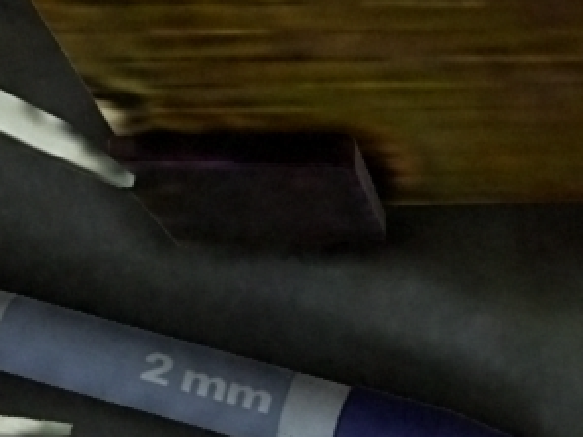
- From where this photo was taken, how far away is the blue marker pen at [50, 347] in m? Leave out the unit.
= 0.398
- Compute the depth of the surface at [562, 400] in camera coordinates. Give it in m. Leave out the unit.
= 0.396
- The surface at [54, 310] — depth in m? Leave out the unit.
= 0.403
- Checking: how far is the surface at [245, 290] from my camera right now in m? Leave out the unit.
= 0.411
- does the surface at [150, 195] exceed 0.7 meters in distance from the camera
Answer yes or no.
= no
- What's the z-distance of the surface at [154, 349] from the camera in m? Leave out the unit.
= 0.396
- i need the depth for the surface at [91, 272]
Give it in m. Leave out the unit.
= 0.418
